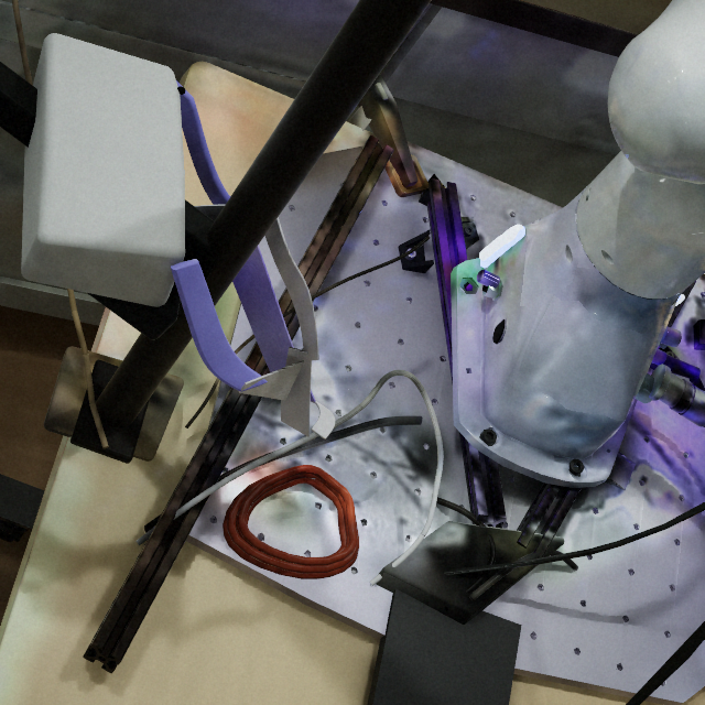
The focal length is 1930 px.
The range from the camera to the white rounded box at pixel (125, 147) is 1.18 m.
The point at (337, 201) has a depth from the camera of 1.57 m.
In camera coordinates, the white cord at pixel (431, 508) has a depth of 1.46 m.
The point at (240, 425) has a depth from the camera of 1.45 m.
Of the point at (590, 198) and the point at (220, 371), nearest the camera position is the point at (220, 371).
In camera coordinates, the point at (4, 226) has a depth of 2.19 m.
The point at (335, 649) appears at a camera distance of 1.44 m.
